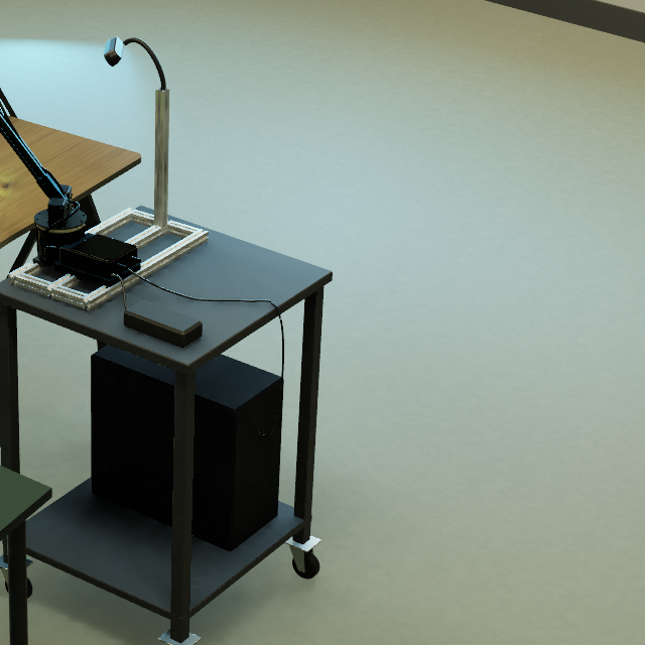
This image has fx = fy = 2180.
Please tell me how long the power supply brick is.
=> 15 centimetres.
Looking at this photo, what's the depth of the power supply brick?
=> 395 centimetres.
